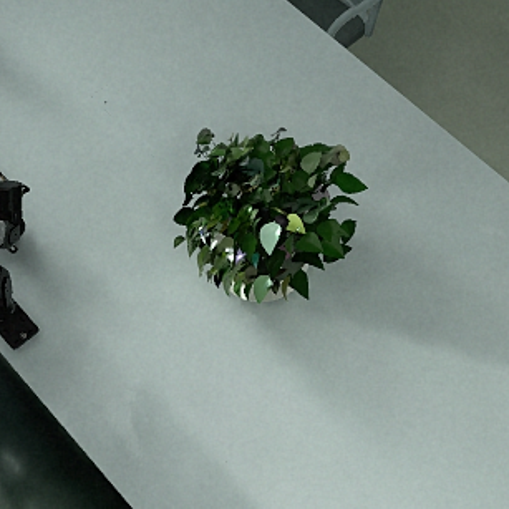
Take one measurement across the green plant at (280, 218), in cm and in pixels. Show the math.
True span ≈ 38.3 cm
Opposite edges: (184, 190), (349, 239)
Apparent span = √((349 - 184)² + (239 - 190)²) = 172 px
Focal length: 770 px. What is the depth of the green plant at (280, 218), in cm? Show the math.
Distance = focal length · true span / apparent span = 770 · 38.3 / 172 = 171.5 cm
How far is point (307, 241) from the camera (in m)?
1.616
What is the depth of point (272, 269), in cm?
167.4
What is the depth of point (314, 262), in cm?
169.7
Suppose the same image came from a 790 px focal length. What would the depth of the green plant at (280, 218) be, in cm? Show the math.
Distance = focal length · true span / apparent span = 790 · 38.3 / 172 = 175.9 cm
